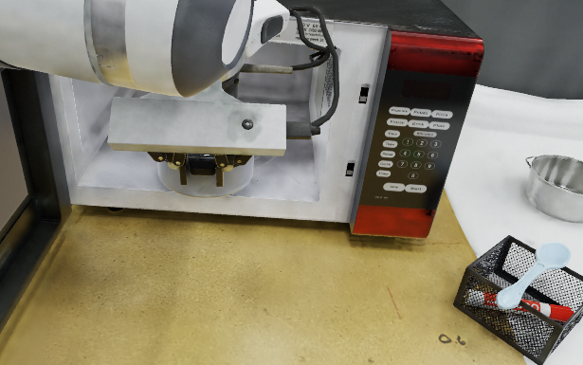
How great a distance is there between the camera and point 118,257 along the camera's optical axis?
610 mm

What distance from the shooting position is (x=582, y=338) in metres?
0.57

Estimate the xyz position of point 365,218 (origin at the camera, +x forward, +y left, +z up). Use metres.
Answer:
(0.633, -0.093, -0.045)

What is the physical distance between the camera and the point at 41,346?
19.52 inches

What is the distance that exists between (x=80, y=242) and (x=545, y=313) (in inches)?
22.06

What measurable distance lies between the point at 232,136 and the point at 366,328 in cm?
28.7

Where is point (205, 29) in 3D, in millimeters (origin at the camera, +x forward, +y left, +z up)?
(269, 46, 81)

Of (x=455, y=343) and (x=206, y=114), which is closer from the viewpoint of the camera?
(x=206, y=114)

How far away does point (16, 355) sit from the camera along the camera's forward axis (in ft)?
1.59

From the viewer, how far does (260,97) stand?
2.977 feet

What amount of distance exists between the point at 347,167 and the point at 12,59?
0.41m

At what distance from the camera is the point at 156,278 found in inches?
23.12

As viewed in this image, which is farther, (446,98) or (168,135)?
(446,98)

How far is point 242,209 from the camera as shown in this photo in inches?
26.08

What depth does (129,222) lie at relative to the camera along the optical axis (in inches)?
26.29

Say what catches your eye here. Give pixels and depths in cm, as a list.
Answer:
- steel pot (558, 180): 84.5 cm
- black mesh basket (545, 354): 52.0 cm

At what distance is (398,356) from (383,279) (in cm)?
11.5

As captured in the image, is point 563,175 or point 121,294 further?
point 563,175
